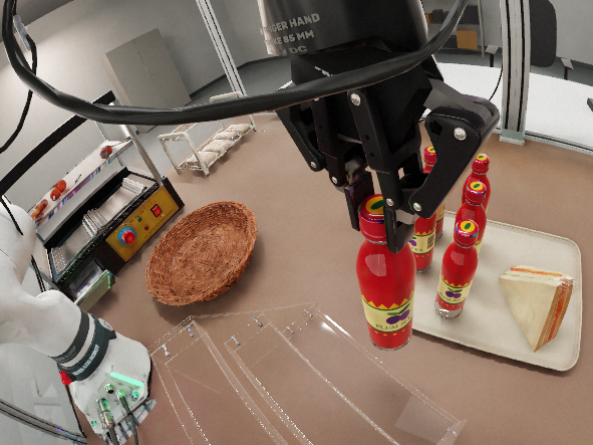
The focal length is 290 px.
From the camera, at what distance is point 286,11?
0.271ft

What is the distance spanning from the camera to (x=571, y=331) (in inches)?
11.01

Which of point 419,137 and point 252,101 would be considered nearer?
point 252,101

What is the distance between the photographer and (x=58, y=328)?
0.307m

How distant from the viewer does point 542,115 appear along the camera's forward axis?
69.9 cm

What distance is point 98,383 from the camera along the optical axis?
36.1 centimetres

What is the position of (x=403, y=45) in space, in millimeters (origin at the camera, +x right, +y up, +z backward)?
(39, 64, -85)

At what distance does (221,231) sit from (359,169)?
0.556 meters

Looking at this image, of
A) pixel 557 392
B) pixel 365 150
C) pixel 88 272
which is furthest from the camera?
pixel 88 272

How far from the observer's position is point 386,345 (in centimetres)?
26.7

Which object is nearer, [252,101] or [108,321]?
[252,101]

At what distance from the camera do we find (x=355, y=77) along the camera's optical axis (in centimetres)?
7.0

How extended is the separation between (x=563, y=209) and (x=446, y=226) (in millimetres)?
299

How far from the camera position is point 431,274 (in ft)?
1.492

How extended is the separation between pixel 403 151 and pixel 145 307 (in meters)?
0.666

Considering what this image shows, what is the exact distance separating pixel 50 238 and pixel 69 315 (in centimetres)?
64.7

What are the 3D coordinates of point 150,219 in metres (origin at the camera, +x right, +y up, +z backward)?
(-0.424, 0.008, -0.758)

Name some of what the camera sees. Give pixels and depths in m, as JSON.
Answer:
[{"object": "clear bottle rack", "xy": [284, 362], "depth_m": 0.350}, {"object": "food machine", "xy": [129, 194], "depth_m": 0.835}, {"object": "food warmer", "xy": [124, 244], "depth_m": 0.707}, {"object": "brown wicker basket", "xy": [179, 293], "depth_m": 0.581}, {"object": "sandwich", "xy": [534, 290], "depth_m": 0.294}, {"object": "red bottle", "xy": [457, 274], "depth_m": 0.309}]
